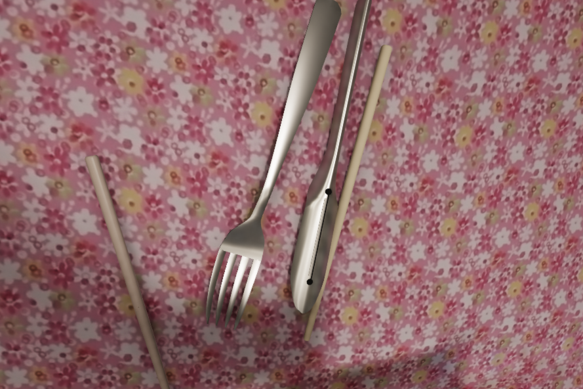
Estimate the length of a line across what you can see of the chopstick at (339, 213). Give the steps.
Actual span ≈ 18.9 cm
Edges: (304, 340), (387, 45)
Apparent span = √((387 - 304)² + (340 - 45)²) = 306 px
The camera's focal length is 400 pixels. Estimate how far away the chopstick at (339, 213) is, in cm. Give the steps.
Distance from the camera = focal length × actual span / apparent span = 400 × 18.9 / 306 = 24.7 cm
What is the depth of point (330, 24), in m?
0.223
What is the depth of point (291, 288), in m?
0.252
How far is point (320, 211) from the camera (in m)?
0.243
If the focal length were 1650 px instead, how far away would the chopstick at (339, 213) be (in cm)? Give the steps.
Distance from the camera = focal length × actual span / apparent span = 1650 × 18.9 / 306 = 101.9 cm
